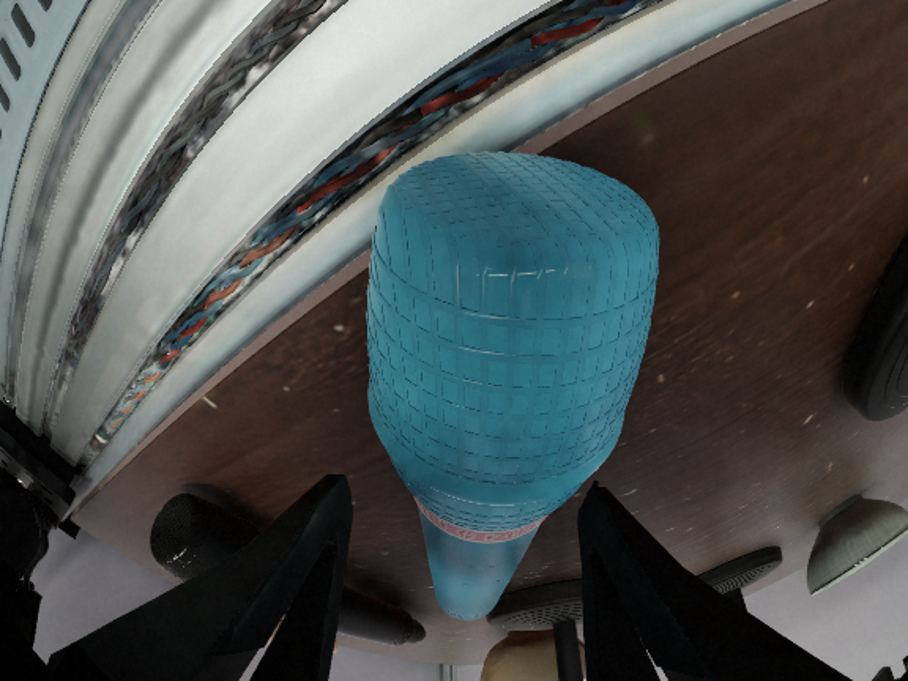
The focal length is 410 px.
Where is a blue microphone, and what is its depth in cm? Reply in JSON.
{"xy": [511, 293], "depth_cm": 3.8}
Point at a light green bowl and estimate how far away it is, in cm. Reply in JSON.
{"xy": [845, 532], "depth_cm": 18.6}
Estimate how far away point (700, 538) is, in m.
0.19
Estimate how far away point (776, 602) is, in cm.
38.9
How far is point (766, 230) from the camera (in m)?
0.08
